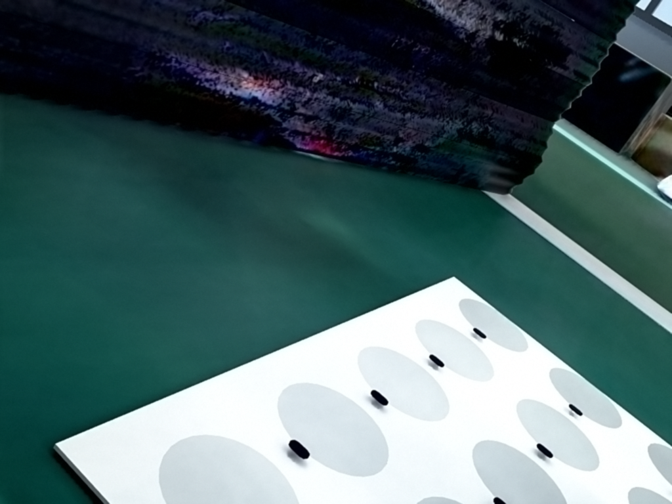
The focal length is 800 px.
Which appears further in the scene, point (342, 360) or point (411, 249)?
point (411, 249)

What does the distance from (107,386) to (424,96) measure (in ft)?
0.941

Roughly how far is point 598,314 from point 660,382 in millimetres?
55

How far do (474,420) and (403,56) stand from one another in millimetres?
208

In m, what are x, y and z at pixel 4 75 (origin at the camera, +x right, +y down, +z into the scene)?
(-0.120, -0.064, 0.289)

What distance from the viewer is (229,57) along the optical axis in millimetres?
338

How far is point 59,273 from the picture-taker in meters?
0.216

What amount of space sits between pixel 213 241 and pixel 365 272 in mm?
71

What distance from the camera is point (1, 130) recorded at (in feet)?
0.877

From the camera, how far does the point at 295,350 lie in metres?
0.240

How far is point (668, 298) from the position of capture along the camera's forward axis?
21.72 inches

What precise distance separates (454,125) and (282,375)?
27.3cm

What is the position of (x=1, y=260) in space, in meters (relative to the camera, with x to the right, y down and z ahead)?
(-0.088, 0.002, 0.208)

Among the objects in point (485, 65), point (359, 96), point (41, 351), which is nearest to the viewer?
point (41, 351)

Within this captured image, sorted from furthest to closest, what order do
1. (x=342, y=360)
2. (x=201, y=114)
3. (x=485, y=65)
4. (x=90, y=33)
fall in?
(x=485, y=65)
(x=201, y=114)
(x=90, y=33)
(x=342, y=360)

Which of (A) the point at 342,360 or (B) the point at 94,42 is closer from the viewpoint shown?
(A) the point at 342,360

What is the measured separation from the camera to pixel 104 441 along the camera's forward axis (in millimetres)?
170

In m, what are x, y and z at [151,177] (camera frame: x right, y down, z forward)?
(-0.069, -0.028, 0.295)

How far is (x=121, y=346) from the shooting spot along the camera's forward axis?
20.4cm

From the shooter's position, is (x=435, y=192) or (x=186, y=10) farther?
(x=435, y=192)

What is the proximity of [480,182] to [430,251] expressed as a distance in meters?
0.155

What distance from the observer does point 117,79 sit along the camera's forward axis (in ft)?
1.035

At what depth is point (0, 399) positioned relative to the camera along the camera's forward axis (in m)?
0.169
